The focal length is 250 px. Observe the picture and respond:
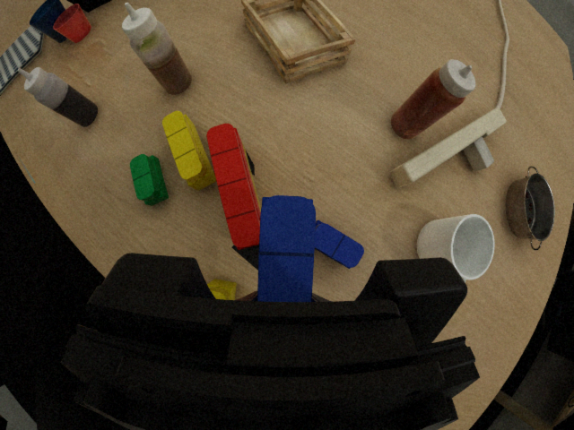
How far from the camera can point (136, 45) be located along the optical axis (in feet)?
0.69

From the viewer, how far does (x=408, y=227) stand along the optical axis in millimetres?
331

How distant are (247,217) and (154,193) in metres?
0.15

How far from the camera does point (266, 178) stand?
33.0 centimetres

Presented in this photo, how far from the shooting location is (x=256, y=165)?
0.33 m

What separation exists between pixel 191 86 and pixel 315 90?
190 mm

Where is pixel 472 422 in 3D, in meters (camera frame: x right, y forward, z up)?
(0.404, 0.308, -0.453)

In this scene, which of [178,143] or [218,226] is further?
[218,226]

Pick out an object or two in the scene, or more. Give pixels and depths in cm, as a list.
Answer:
- red sauce bottle (426, 114): 25.6 cm
- blue cup (60, 39): 33.1 cm
- white power strip (438, 150): 29.1 cm
- blue building block (284, 245): 12.9 cm
- small wooden crate (289, 26): 34.4 cm
- dark sauce bottle (57, 99): 23.3 cm

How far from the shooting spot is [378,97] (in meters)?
0.34

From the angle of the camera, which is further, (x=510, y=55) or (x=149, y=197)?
(x=510, y=55)

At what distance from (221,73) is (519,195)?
0.53 meters

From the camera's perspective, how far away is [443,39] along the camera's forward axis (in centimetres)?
35.9

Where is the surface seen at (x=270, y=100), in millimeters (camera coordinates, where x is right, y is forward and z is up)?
(-24, 338, 165)

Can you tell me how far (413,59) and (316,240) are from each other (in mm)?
369

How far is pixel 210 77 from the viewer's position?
1.112 ft

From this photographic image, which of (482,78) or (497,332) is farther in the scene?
(482,78)

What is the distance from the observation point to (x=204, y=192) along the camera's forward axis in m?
0.33
